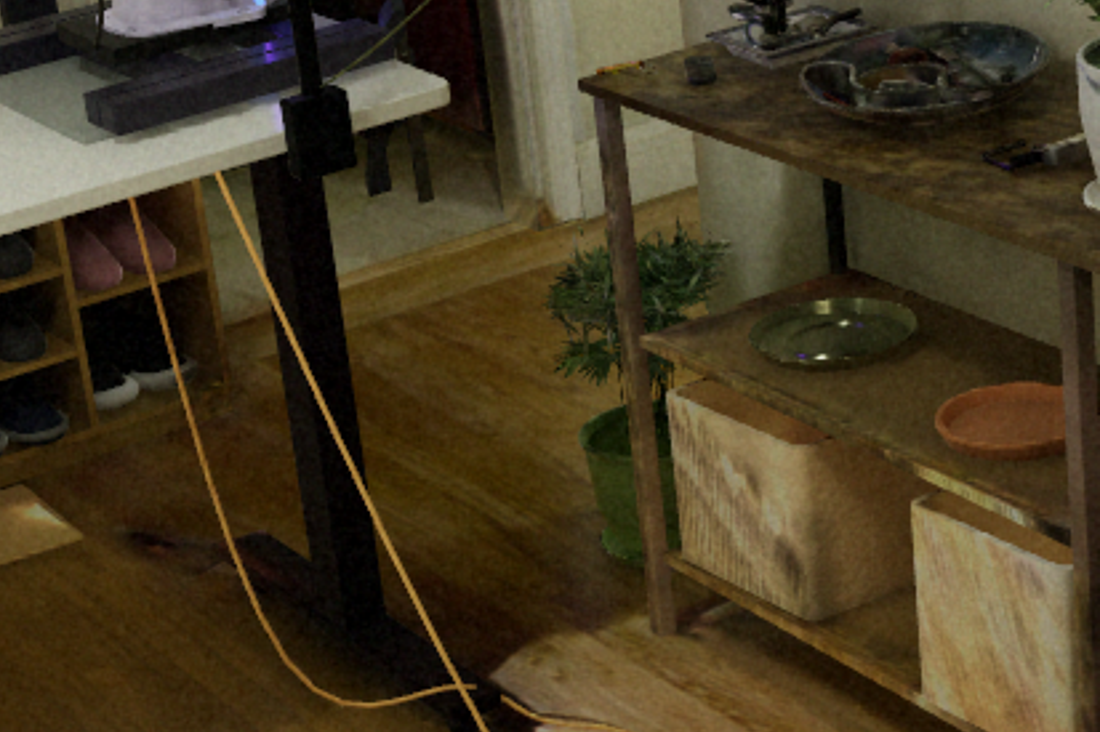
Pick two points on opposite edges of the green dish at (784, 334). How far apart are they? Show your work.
Real span ≈ 20.9 cm
Edge pixels: (748, 335), (916, 335)
Apparent span = 916 − 748 = 168 px
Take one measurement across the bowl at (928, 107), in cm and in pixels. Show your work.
Real span ≈ 27.3 cm
Edge pixels: (799, 73), (1038, 73)
Apparent span = 1038 − 799 = 239 px
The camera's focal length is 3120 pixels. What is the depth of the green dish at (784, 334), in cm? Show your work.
Depth = focal length × real span / apparent span = 3120 × 20.9 / 168 = 388.1 cm
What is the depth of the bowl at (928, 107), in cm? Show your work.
Depth = focal length × real span / apparent span = 3120 × 27.3 / 239 = 356.4 cm
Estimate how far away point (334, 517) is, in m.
3.997
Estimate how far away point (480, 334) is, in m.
5.189
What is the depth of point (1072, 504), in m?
3.197
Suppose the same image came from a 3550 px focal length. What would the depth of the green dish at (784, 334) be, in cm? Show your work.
Depth = focal length × real span / apparent span = 3550 × 20.9 / 168 = 441.6 cm
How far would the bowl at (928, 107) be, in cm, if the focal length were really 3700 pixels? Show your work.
Depth = focal length × real span / apparent span = 3700 × 27.3 / 239 = 422.6 cm
